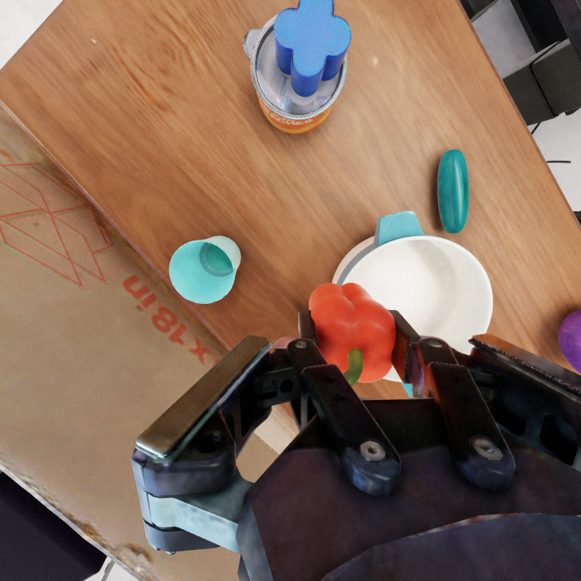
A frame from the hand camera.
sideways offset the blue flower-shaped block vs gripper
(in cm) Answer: left 2 cm
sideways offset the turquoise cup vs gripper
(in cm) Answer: left 11 cm
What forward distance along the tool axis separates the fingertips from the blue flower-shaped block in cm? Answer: 5 cm
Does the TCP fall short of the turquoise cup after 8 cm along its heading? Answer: yes
